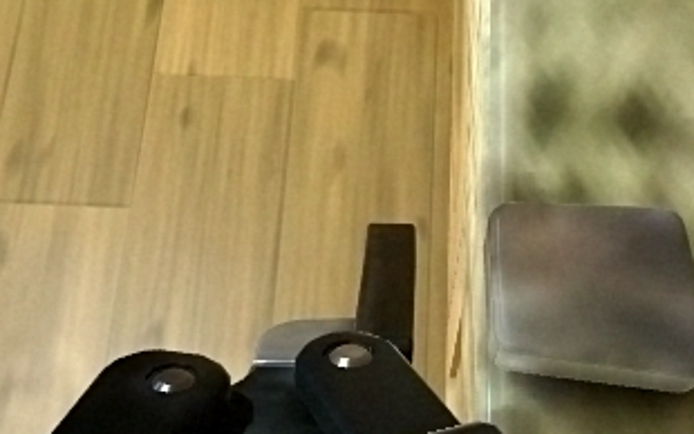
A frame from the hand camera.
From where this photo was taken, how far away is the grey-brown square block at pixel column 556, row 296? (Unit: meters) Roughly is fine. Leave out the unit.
0.18

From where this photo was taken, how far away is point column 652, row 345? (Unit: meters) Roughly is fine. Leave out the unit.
0.18

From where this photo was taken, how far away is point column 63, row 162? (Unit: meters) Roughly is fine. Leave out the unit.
1.16

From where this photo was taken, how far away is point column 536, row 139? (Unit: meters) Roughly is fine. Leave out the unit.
0.21

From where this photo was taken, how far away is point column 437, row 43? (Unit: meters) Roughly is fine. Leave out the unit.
1.20

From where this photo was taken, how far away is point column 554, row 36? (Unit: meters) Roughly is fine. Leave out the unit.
0.22

